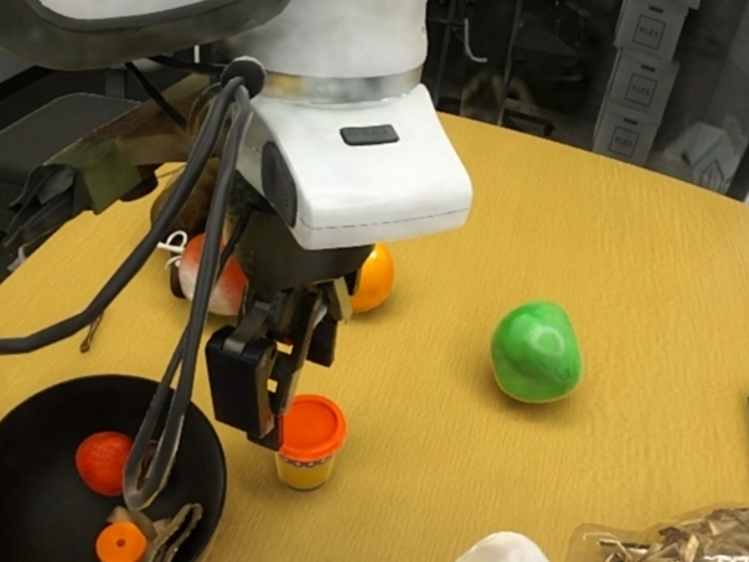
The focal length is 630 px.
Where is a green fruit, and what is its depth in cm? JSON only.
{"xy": [545, 350], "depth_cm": 46.9}
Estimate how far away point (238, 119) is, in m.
0.13
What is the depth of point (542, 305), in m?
0.49
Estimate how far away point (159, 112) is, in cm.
25.3
